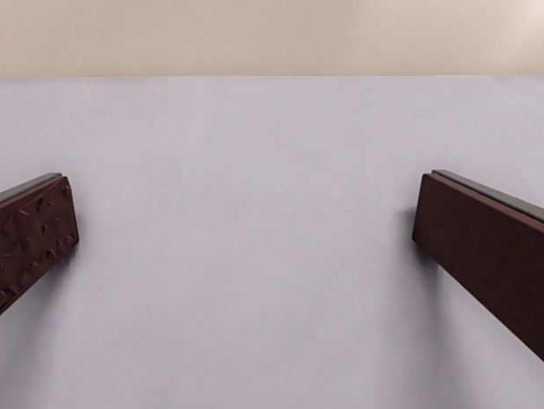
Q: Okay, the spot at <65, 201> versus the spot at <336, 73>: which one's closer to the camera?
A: the spot at <65, 201>
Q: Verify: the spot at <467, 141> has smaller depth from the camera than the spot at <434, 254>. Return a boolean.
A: false
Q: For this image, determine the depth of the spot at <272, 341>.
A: roughly 8.8 cm
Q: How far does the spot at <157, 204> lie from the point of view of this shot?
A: roughly 10.5 cm
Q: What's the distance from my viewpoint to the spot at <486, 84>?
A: roughly 13.5 cm
